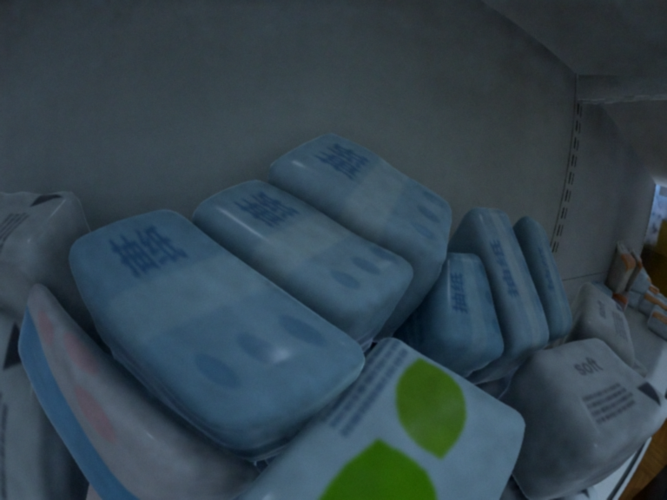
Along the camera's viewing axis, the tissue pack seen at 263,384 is 7.8 centimetres out.
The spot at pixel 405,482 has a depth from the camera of 7.4 centimetres.
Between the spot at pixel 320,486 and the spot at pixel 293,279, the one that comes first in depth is the spot at pixel 320,486.
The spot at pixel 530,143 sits 29.3 centimetres from the camera.
